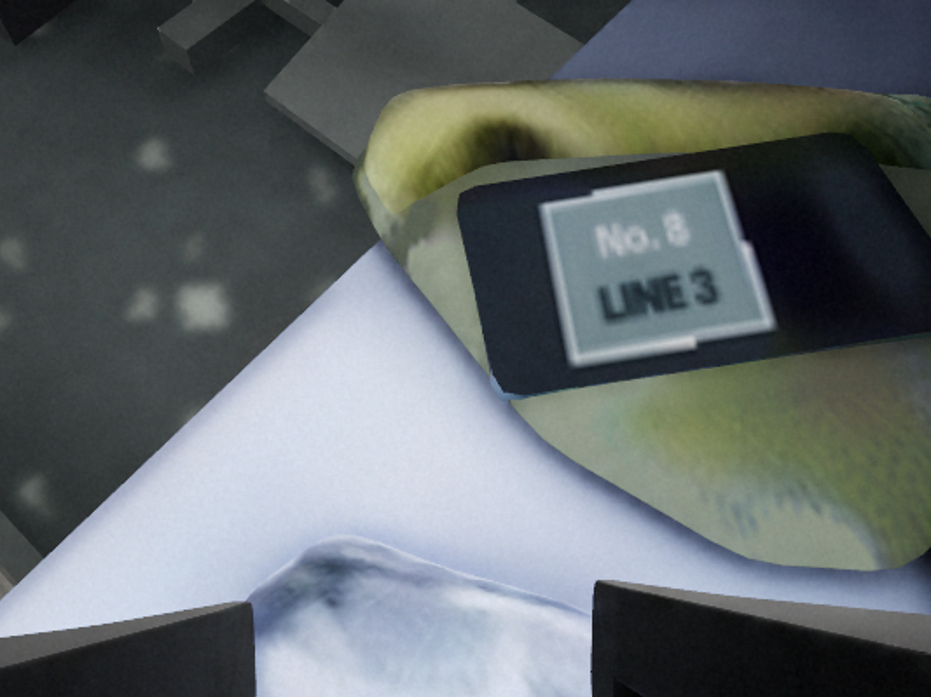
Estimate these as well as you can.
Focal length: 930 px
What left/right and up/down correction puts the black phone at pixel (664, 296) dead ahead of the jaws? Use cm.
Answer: Right by 7.3 centimeters, then up by 2.2 centimeters.
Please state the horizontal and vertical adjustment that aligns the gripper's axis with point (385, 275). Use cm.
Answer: Left by 1.9 centimeters, then up by 2.6 centimeters.
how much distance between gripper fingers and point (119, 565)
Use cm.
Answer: 19.2 centimeters.
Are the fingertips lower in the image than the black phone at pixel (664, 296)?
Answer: Yes.
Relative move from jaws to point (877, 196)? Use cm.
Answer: Right by 14.5 centimeters, then up by 5.3 centimeters, then forward by 20.3 centimeters.
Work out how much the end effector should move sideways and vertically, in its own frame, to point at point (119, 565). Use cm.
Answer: Left by 9.6 centimeters, then down by 5.6 centimeters.
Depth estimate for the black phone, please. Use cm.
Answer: 29.7 centimeters.
